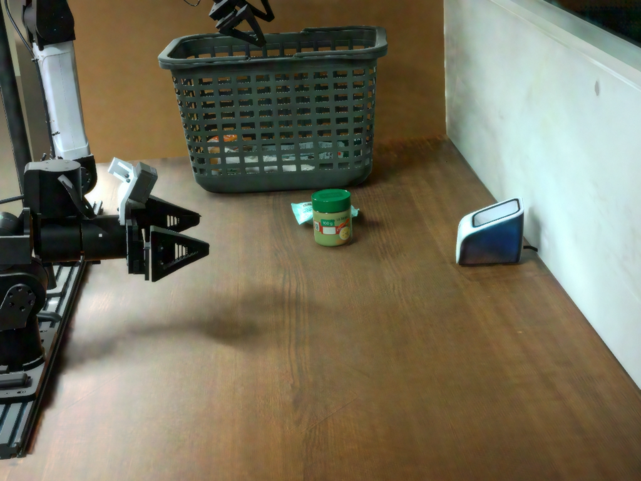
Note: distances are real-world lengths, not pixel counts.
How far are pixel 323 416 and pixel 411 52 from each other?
4.213 ft

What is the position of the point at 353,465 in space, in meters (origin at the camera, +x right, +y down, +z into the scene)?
(0.037, 0.249, 1.201)

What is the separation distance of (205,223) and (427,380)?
29.01 inches

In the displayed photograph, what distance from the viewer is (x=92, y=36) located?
232.7cm

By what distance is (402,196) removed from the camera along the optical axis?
2072mm

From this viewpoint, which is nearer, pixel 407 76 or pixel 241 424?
pixel 241 424

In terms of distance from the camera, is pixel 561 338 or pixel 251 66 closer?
pixel 561 338

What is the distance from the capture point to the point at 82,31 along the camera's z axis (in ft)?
7.62

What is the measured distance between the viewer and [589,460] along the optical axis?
118.4cm

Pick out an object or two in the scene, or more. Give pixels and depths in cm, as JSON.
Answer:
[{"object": "grey plastic basket", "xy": [350, 58], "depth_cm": 198.9}, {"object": "barcode scanner", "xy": [489, 232], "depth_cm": 169.3}]

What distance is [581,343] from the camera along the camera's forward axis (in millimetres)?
1448

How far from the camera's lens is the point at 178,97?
2.07 metres

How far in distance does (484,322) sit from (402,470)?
0.39 meters

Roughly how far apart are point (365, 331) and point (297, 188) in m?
0.65

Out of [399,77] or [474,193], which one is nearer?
[474,193]

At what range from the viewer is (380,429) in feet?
4.17

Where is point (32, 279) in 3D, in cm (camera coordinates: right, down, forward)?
(-36.0, 4.9, 136.0)

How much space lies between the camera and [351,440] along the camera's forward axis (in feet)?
4.11
